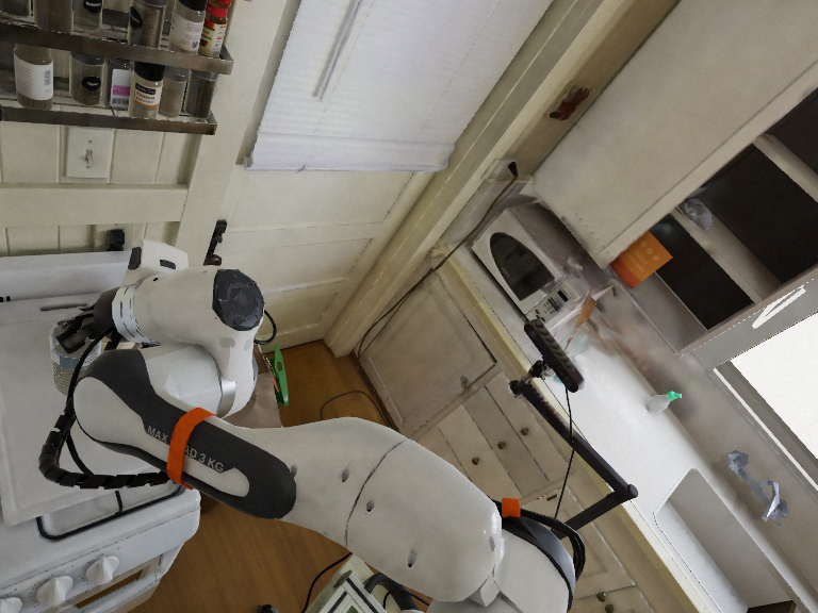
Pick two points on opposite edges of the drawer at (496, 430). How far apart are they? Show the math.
Physical size ≈ 43.1 cm
Edges: (473, 395), (537, 489)
Size in pixels = √((537 − 473)² + (489 − 395)²) = 114 px
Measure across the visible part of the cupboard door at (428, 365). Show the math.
Physical size ≈ 48.6 cm
Edges: (389, 320), (455, 396)
Size in pixels = √((455 − 389)² + (396 − 320)²) = 101 px
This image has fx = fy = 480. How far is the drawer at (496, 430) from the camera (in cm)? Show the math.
Depth = focal length × physical size ÷ size in pixels = 480 × 43.1 ÷ 114 = 181.5 cm
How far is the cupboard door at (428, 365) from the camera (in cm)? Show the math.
Depth = focal length × physical size ÷ size in pixels = 480 × 48.6 ÷ 101 = 231.0 cm
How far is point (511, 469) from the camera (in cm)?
191.2
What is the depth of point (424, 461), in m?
0.411
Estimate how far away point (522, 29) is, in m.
1.349
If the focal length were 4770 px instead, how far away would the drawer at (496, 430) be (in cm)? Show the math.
Depth = focal length × physical size ÷ size in pixels = 4770 × 43.1 ÷ 114 = 1803.4 cm
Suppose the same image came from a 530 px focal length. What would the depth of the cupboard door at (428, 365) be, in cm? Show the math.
Depth = focal length × physical size ÷ size in pixels = 530 × 48.6 ÷ 101 = 255.0 cm
